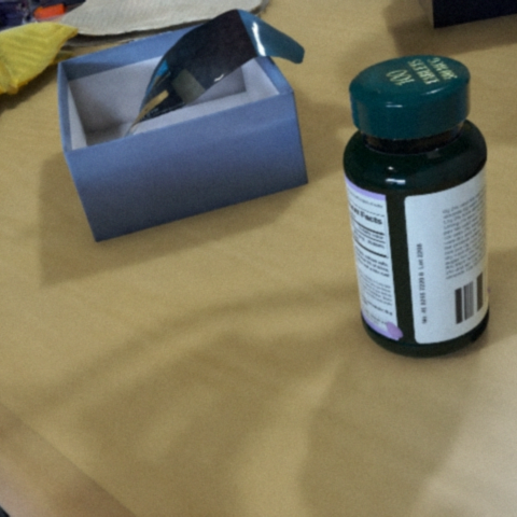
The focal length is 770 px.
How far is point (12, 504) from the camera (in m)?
0.292
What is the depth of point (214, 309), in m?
0.354
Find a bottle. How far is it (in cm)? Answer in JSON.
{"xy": [444, 276], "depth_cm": 27.5}
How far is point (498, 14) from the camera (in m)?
0.586
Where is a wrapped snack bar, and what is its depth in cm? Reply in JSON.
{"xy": [200, 55], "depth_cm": 45.7}
